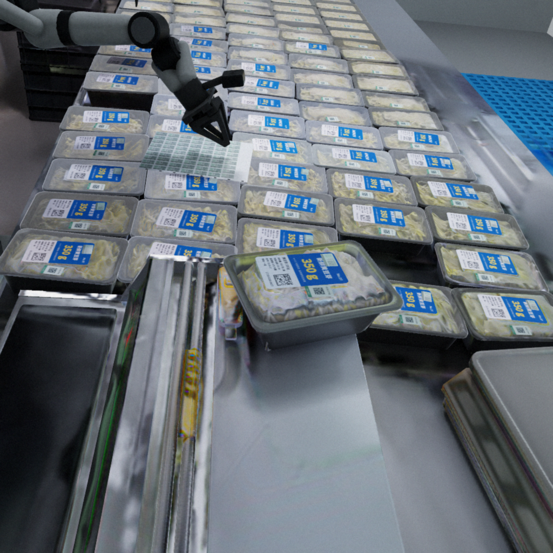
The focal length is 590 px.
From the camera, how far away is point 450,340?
2.992ft

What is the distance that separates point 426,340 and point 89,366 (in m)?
0.503

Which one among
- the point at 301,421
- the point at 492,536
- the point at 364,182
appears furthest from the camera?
the point at 364,182

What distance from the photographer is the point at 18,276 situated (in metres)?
0.894

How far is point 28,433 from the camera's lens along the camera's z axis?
0.631 meters

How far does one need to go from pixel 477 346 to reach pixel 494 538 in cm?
30.3

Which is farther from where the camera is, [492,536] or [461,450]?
[461,450]

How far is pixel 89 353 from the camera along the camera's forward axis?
2.389 feet

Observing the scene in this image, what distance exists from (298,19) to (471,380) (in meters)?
1.747

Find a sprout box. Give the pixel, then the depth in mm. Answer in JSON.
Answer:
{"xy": [393, 101], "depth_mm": 1619}

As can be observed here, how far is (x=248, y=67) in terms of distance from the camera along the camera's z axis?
1695mm

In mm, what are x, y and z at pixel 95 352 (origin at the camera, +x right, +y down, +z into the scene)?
(-225, 94, 731)

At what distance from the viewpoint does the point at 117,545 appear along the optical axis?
18.99 inches

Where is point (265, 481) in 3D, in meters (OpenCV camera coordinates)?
(-0.010, 0.191, 0.545)

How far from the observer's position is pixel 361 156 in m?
1.322

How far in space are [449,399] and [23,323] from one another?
22.63 inches

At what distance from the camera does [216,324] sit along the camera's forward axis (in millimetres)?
701

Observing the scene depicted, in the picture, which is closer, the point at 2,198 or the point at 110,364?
the point at 110,364
